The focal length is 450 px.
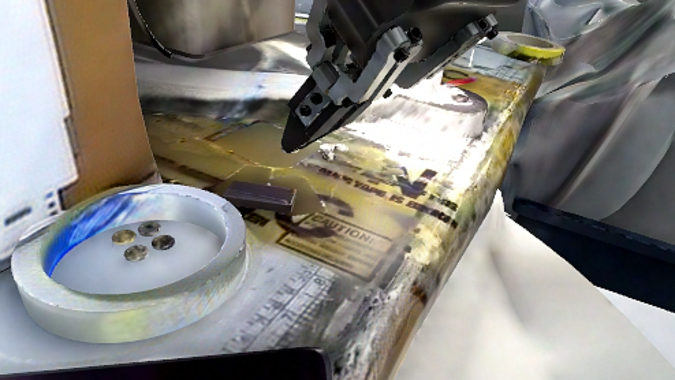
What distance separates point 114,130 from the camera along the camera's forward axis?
233 mm

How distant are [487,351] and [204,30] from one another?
0.34 meters

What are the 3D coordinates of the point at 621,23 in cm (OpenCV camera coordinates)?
(39.4, -23.0, 57.2)

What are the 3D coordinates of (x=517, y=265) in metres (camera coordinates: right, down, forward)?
(0.146, 0.061, 0.341)

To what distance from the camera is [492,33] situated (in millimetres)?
193

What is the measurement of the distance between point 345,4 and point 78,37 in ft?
0.41

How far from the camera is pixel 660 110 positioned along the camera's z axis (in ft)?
1.79

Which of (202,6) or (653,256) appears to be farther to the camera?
(653,256)

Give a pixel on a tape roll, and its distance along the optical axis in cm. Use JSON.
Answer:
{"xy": [37, 243], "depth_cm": 20.2}

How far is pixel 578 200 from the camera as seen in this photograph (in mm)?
773

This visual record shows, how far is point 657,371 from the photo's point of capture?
0.909 feet

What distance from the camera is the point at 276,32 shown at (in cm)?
48.8

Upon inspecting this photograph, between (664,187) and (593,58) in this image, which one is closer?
(593,58)

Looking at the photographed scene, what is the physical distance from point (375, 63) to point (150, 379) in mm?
130

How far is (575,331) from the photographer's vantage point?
0.30m

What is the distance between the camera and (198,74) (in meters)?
0.39

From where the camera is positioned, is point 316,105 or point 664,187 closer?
point 316,105

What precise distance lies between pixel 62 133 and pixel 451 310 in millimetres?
249
